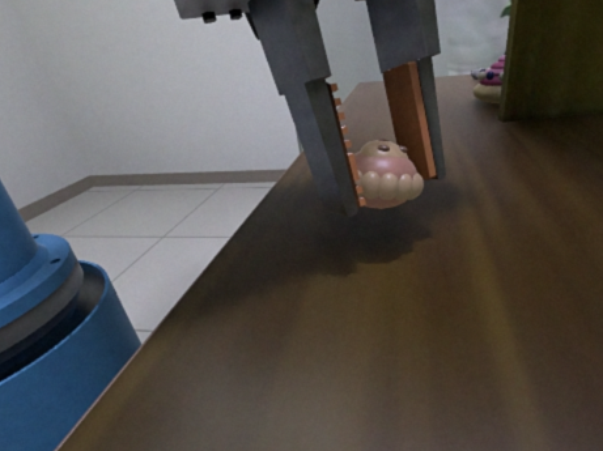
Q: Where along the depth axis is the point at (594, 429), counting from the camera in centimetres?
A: 6.3 cm
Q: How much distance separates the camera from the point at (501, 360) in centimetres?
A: 8.0 cm
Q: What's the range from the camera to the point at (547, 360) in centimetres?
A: 7.7 cm
